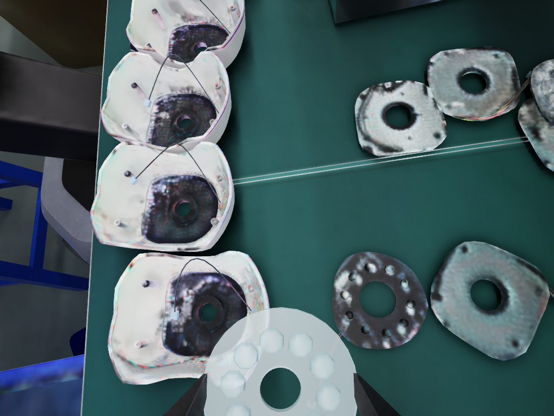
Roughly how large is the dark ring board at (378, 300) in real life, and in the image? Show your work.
Real size ~ 5.6 cm
Edges: (332, 296), (428, 306)
Size in pixels = sqrt((428 - 332)**2 + (306 - 296)**2) = 97 px
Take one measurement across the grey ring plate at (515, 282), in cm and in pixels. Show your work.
Real size ~ 5.8 cm
Edges: (466, 342), (511, 253)
Size in pixels = sqrt((511 - 466)**2 + (342 - 253)**2) = 100 px
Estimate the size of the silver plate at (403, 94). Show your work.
Real size ~ 5.9 cm
Edges: (356, 124), (442, 111)
Size in pixels = sqrt((442 - 356)**2 + (124 - 111)**2) = 87 px
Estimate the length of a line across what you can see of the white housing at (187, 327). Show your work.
Real size ~ 6.6 cm
Edges: (186, 256), (189, 377)
Size in pixels = sqrt((189 - 186)**2 + (377 - 256)**2) = 121 px
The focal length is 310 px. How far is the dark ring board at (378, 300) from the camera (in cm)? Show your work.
Distance from the camera = focal length * real size / size in pixels = 310 * 5.6 / 97 = 17.9 cm
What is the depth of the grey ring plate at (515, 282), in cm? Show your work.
Distance from the camera = focal length * real size / size in pixels = 310 * 5.8 / 100 = 18.0 cm
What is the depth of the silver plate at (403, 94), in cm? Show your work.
Distance from the camera = focal length * real size / size in pixels = 310 * 5.9 / 87 = 21.0 cm
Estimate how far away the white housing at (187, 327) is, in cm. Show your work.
Distance from the camera = focal length * real size / size in pixels = 310 * 6.6 / 121 = 16.9 cm
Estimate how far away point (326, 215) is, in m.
0.21
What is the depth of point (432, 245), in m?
0.20
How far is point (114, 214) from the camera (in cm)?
20.3
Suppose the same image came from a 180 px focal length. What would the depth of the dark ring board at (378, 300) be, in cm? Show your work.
Distance from the camera = focal length * real size / size in pixels = 180 * 5.6 / 97 = 10.4 cm
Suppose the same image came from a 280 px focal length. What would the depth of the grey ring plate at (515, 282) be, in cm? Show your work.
Distance from the camera = focal length * real size / size in pixels = 280 * 5.8 / 100 = 16.2 cm
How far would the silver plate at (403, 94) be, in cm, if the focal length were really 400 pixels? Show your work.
Distance from the camera = focal length * real size / size in pixels = 400 * 5.9 / 87 = 27.1 cm
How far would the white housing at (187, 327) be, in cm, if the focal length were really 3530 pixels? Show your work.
Distance from the camera = focal length * real size / size in pixels = 3530 * 6.6 / 121 = 192.5 cm
